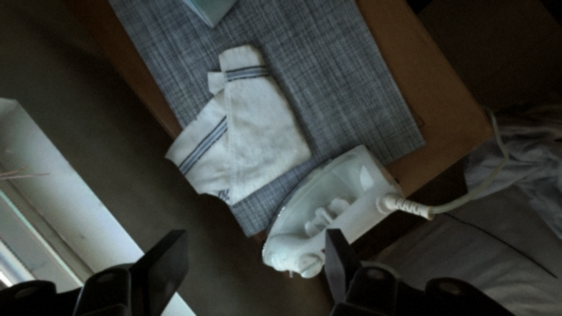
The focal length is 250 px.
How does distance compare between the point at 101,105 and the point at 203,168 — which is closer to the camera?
the point at 203,168

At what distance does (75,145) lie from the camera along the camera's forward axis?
336 millimetres

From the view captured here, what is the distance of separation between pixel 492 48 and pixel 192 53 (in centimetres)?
112.6

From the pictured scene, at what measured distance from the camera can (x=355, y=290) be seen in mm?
68

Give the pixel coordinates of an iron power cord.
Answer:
(439,210)

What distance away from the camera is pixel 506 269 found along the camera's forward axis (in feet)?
1.53

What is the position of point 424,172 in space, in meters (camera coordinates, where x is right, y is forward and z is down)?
(0.232, 0.409, 0.023)

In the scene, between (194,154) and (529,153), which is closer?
(194,154)

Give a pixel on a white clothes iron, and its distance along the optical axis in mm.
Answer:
(346,205), 353 mm

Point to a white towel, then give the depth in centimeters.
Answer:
(232, 152), 40.8 centimeters

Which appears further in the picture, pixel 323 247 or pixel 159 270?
pixel 323 247

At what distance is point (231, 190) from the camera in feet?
1.37

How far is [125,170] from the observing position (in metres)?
0.39

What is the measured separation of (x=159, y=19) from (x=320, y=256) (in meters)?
0.42

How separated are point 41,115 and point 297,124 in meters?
0.34

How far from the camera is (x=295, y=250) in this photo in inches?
12.44

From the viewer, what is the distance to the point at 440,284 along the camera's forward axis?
2.77 inches

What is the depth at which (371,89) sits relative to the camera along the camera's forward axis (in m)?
0.40

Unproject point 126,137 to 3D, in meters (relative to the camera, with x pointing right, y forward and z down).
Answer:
(-0.276, 0.450, -0.037)

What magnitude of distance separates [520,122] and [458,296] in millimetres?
720
